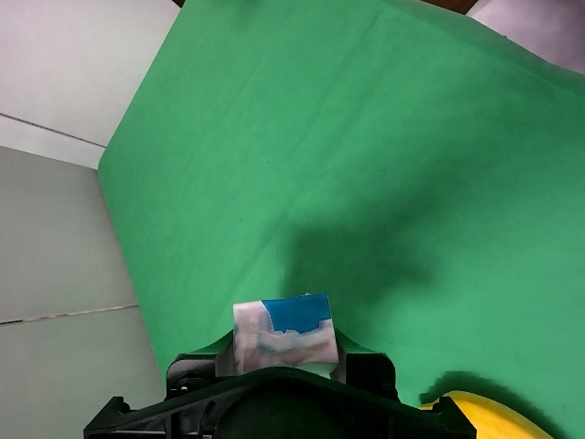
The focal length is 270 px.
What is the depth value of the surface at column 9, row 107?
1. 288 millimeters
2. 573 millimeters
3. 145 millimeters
2
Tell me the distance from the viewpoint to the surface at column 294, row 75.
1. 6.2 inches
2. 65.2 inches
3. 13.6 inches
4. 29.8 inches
3
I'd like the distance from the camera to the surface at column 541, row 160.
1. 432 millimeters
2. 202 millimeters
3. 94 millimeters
2
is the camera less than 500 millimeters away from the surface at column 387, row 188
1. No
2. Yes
2
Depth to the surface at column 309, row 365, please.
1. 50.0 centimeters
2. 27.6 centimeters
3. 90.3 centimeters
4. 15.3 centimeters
4
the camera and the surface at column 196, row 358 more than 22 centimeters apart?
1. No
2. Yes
1
